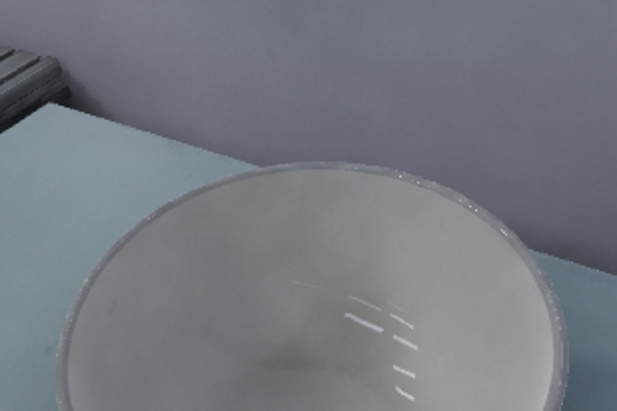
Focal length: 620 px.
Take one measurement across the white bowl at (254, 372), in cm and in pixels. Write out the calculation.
True size ≈ 11.7 cm
Edges: (57, 350), (568, 350)
Apparent size = 568 - 57 = 511 px
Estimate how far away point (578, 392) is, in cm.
19.4
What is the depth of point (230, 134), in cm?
37.2
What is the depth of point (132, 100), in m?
0.41
